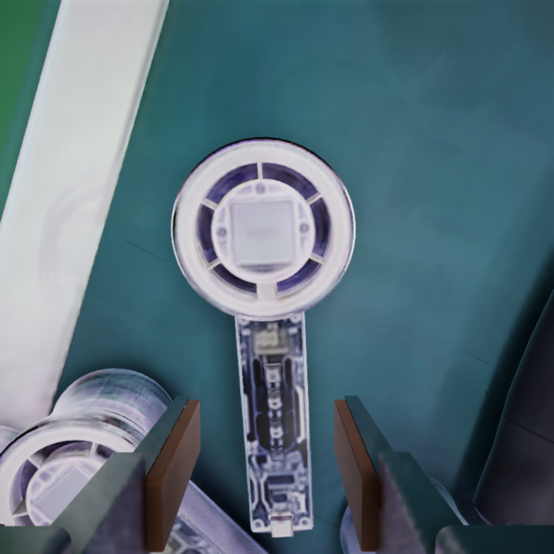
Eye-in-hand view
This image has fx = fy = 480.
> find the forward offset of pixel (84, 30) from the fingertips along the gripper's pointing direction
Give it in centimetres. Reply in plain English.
I'd say 7.3 cm.
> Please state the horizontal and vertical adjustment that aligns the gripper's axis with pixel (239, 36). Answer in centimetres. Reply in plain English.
The alignment correction needed for pixel (239, 36) in the gripper's own frame is 1.3 cm to the left and 13.7 cm up.
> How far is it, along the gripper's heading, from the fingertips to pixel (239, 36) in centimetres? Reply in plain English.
7.5 cm in the pointing direction.
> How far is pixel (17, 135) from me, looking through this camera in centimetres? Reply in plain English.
Close to 21.4 cm.
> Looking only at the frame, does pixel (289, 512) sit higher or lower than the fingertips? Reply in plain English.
Pixel (289, 512) is lower in the frame.
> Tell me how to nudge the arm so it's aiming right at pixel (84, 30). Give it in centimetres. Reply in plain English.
Slide 7.7 cm to the left and 13.9 cm up.
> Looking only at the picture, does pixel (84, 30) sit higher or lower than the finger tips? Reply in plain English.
Pixel (84, 30) is higher in the picture.
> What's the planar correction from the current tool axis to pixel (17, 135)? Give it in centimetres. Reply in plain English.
The sideways and vertical offset from the gripper's axis to pixel (17, 135) is 11.2 cm to the left and 9.8 cm up.
